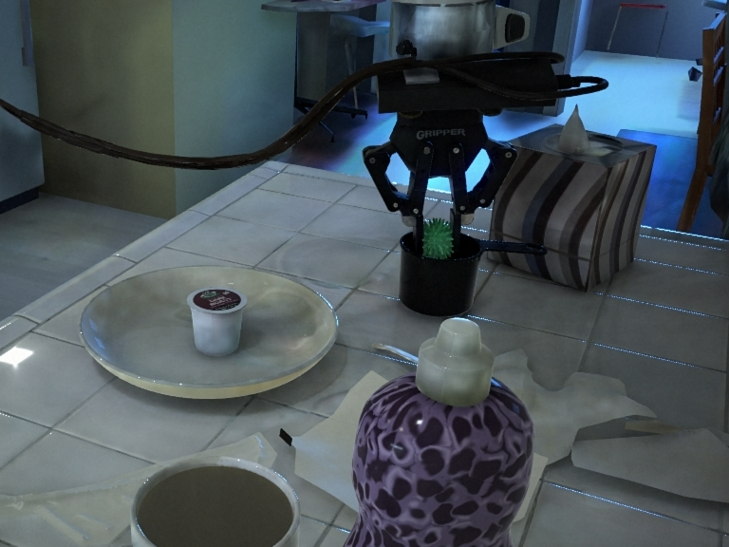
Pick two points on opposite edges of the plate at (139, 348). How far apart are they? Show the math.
Physical span ≈ 21.6 cm
Edges: (77, 331), (337, 331)
Apparent span = 337 - 77 = 260 px
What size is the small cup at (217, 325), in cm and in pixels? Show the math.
Physical span ≈ 6.0 cm
Edges: (217, 286), (217, 356)
Apparent span = 356 - 286 = 70 px
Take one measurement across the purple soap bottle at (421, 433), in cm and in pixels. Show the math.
Physical span ≈ 6.3 cm
Edges: (357, 427), (534, 446)
Apparent span = √((534 - 357)² + (446 - 427)²) = 178 px
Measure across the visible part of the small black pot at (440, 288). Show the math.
Physical span ≈ 6.4 cm
Edges: (472, 305), (473, 238)
Apparent span = √((473 - 472)² + (305 - 238)²) = 67 px
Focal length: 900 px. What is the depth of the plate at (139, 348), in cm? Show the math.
Distance = focal length · physical span / apparent span = 900 · 21.6 / 260 = 74.8 cm
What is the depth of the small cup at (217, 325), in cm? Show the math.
Distance = focal length · physical span / apparent span = 900 · 6.0 / 70 = 77.1 cm
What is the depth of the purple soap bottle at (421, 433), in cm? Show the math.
Distance = focal length · physical span / apparent span = 900 · 6.3 / 178 = 31.9 cm
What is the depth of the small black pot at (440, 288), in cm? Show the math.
Distance = focal length · physical span / apparent span = 900 · 6.4 / 67 = 86.0 cm
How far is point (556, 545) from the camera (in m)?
0.560
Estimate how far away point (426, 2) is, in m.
0.714
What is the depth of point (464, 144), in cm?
78.9
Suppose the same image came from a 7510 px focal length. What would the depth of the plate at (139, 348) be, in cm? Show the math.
Distance = focal length · physical span / apparent span = 7510 · 21.6 / 260 = 623.9 cm
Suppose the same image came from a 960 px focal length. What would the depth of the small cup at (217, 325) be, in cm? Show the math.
Distance = focal length · physical span / apparent span = 960 · 6.0 / 70 = 82.3 cm
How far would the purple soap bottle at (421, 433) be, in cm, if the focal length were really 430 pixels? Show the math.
Distance = focal length · physical span / apparent span = 430 · 6.3 / 178 = 15.2 cm
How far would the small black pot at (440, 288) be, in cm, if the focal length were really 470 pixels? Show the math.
Distance = focal length · physical span / apparent span = 470 · 6.4 / 67 = 44.9 cm
